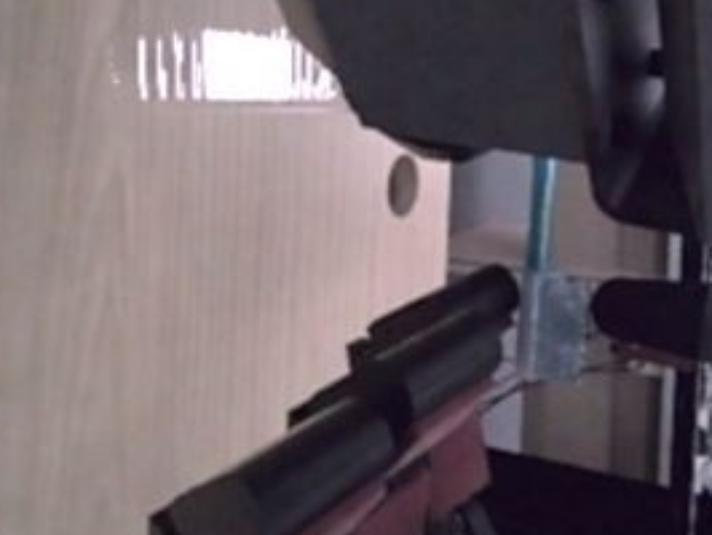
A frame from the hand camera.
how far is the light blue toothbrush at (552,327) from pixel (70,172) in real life 22.2 centimeters
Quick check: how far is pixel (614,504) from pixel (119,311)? 126.5 centimeters
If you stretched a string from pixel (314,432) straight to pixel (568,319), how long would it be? 7.4 centimeters
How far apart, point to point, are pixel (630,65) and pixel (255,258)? 35.2 centimeters
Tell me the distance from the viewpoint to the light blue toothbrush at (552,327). 17.3 centimeters
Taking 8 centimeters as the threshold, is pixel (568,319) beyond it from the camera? Yes
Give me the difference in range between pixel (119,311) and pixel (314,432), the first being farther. 22.0 centimeters
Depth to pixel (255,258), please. 41.8 centimeters
